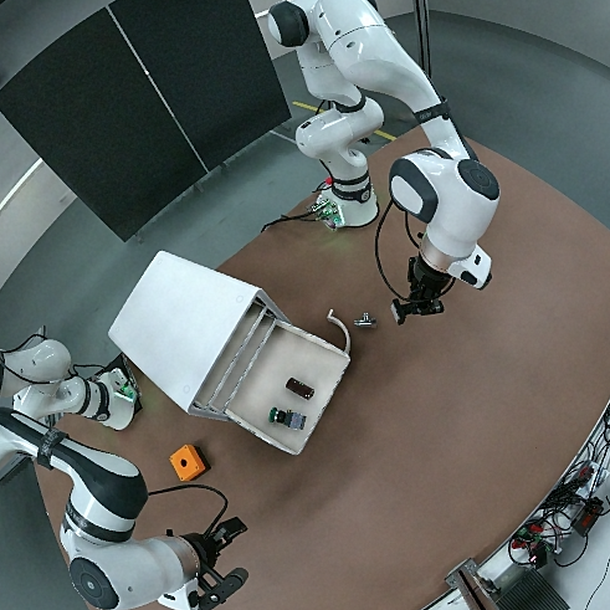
- Let me know whether the spot at (305, 260) is farther from the camera than 26 inches.
- Yes
- What's the depth to the spot at (375, 281)? I need it in inches. Roughly is fine.
- 35 inches
- The spot at (339, 235) or the white drawer cabinet seen at (183, 331), farther from camera?
- The spot at (339, 235)
- So how far away from us is the spot at (436, 131) in this picture? I need it in inches. Roughly is fine.
- 18 inches
